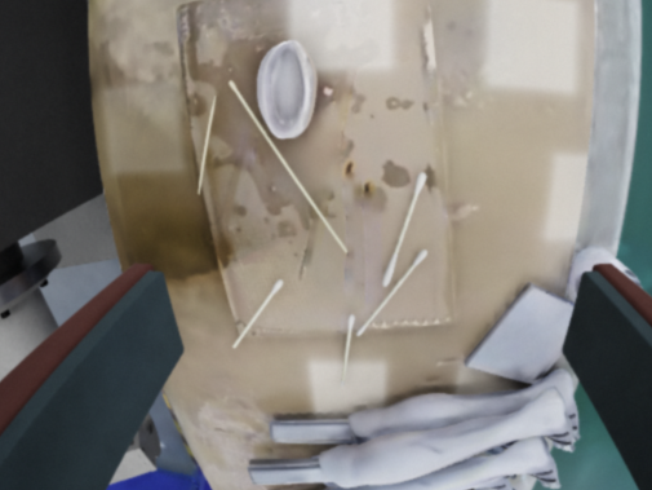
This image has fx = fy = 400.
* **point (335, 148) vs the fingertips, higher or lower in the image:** higher
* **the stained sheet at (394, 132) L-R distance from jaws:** right: 1 cm
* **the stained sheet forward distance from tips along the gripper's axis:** 13 cm
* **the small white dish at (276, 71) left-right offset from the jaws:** left: 5 cm
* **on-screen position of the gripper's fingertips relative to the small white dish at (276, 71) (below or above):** below
